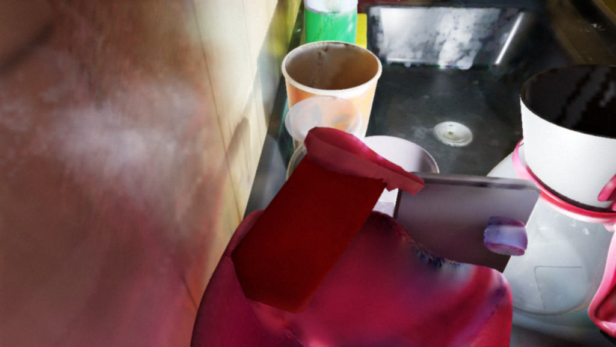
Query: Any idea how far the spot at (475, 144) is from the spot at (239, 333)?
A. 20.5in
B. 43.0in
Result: A. 20.5in
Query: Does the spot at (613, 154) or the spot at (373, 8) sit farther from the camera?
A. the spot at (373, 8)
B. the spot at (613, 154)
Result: A. the spot at (373, 8)
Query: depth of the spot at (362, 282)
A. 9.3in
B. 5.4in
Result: A. 9.3in
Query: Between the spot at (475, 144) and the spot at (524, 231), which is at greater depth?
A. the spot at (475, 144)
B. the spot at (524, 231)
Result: A. the spot at (475, 144)
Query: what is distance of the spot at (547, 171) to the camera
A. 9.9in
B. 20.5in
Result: A. 9.9in
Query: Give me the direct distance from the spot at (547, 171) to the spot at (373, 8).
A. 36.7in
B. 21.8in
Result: B. 21.8in
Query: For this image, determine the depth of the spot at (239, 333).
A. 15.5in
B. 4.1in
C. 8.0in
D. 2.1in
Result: C. 8.0in
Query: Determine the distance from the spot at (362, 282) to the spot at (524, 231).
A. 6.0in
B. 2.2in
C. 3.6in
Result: C. 3.6in
